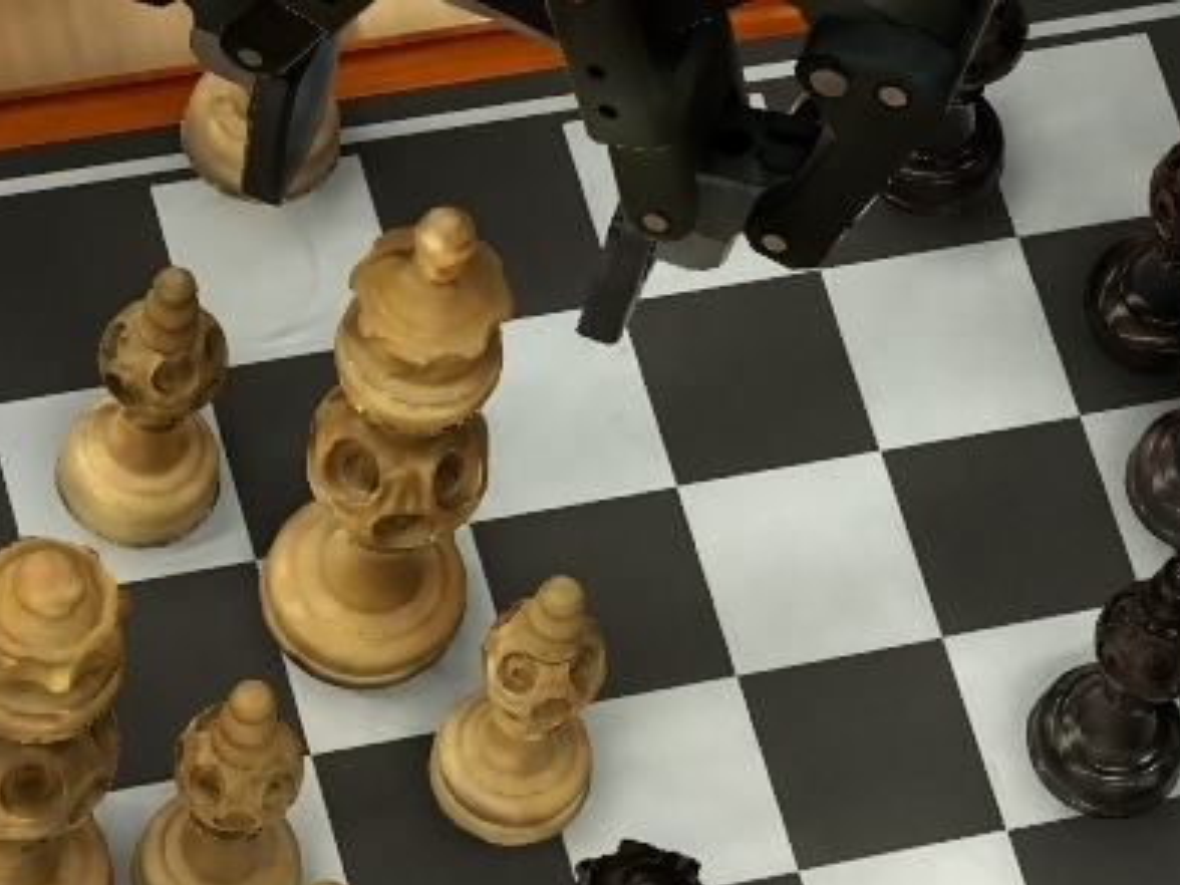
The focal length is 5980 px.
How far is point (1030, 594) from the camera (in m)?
1.089
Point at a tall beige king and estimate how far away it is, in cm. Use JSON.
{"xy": [413, 368], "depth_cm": 97.6}
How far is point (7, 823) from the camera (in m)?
0.971
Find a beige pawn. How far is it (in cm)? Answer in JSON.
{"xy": [152, 413], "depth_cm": 102.3}
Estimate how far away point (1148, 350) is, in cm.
111.0
